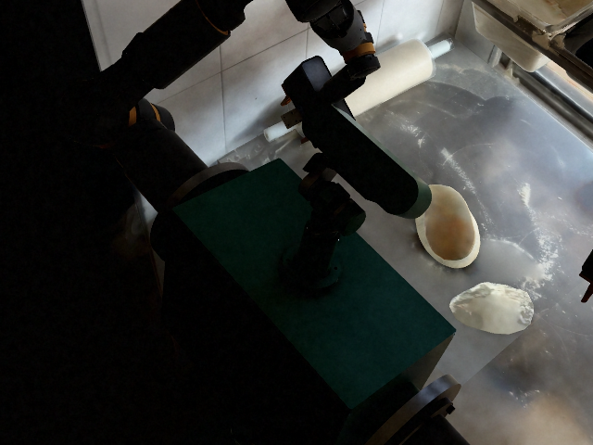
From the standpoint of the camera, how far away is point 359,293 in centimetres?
86.1

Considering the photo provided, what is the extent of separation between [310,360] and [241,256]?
0.150 m

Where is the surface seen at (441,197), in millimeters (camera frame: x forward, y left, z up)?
(1391, -266, 47)

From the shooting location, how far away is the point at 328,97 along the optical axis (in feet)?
4.224

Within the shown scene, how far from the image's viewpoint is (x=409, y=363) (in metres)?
0.811

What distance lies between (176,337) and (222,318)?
172 mm

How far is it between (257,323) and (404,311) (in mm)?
166

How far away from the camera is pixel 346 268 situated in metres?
0.881

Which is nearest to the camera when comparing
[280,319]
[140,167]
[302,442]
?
[280,319]

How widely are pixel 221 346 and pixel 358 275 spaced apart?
7.77 inches

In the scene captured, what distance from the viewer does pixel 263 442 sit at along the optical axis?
3.162ft

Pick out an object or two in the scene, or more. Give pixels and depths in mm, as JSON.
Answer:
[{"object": "folded oval dough", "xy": [455, 222], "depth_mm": 1351}, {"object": "metal rack", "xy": [571, 69], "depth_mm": 1189}]

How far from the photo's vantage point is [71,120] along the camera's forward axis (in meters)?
1.023

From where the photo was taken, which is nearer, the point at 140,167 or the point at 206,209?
the point at 206,209

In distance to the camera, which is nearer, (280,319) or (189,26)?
(280,319)

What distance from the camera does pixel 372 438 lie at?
2.599 feet

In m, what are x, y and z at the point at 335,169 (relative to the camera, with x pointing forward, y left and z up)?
(0.762, -0.040, 0.054)

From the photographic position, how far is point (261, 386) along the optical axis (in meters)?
0.897
